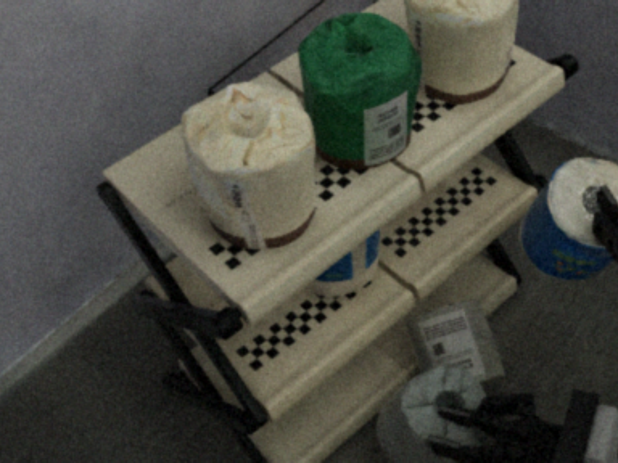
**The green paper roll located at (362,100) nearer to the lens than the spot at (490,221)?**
yes

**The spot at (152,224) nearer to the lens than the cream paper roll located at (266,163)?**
no

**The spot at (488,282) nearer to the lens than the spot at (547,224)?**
no

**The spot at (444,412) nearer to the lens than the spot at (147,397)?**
yes

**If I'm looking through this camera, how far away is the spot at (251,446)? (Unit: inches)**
about 41.8 in

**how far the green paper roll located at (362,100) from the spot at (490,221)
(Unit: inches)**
about 13.9 in

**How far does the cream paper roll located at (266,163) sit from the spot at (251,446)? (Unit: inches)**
about 19.1 in

